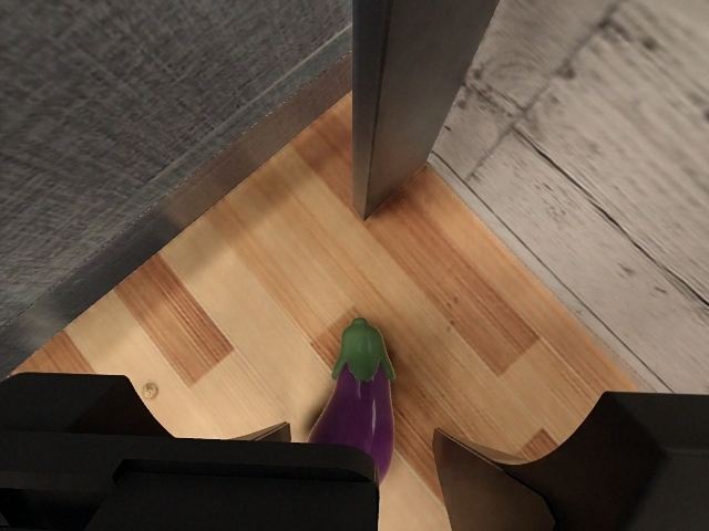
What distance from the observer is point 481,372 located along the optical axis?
16.3 cm

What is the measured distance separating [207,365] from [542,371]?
0.550 feet

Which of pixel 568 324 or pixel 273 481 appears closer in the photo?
pixel 273 481

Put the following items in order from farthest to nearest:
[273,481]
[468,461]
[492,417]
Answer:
[492,417], [468,461], [273,481]

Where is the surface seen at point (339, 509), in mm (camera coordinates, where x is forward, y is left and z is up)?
(34, 2, -25)

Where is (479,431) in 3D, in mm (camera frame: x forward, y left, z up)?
(159, -61, -81)

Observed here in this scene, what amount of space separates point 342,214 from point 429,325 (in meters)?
0.074

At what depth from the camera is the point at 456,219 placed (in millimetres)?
173

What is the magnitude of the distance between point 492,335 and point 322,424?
94mm

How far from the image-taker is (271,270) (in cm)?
17.2

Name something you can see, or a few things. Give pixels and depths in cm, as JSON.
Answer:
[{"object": "purple eggplant", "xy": [371, 374], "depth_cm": 14.9}]

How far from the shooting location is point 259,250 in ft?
0.569

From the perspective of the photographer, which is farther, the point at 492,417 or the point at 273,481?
the point at 492,417

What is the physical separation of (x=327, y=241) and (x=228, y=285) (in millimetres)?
57

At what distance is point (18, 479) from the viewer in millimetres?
37

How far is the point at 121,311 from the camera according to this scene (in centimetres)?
17.1

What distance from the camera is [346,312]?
16.8 cm

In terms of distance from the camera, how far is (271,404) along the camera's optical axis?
0.163 meters
